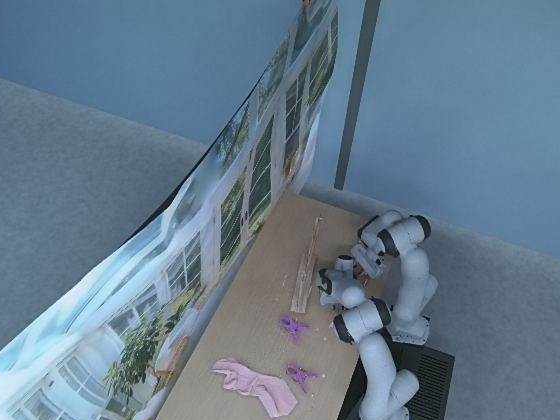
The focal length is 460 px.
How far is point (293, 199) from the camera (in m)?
2.610
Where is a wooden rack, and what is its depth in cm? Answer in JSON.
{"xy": [297, 306], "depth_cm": 225.8}
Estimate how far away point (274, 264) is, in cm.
238.3
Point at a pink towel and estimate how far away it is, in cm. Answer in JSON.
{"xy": [236, 379], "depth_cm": 204.9}
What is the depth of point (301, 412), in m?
2.016
